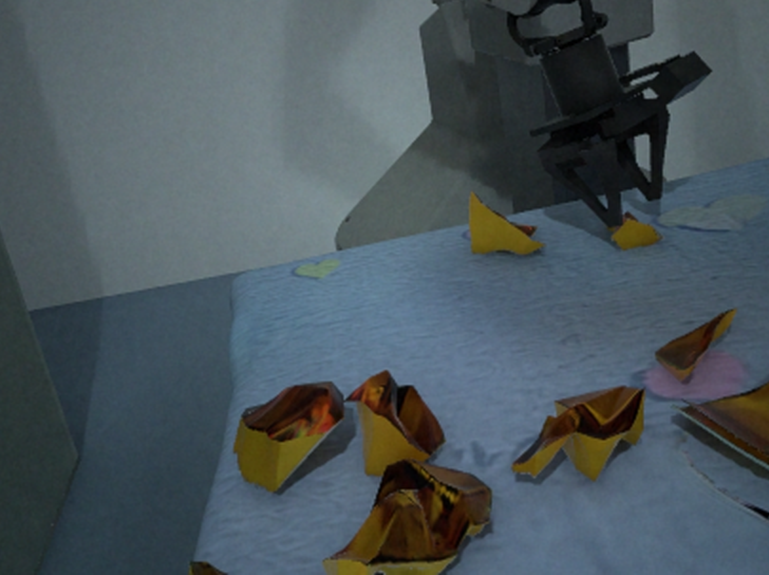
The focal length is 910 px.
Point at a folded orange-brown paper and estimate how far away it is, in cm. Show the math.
Pixel: (397, 439)
Endpoints: (361, 430), (428, 407)
Apparent span = sqrt((428 - 361)^2 + (430 - 407)^2) = 71 px
Physical span ≈ 4.5 cm
Depth = focal length * physical span / apparent span = 910 * 4.5 / 71 = 57.7 cm
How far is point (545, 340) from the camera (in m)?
0.670
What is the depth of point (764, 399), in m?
0.559
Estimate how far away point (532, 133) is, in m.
0.770
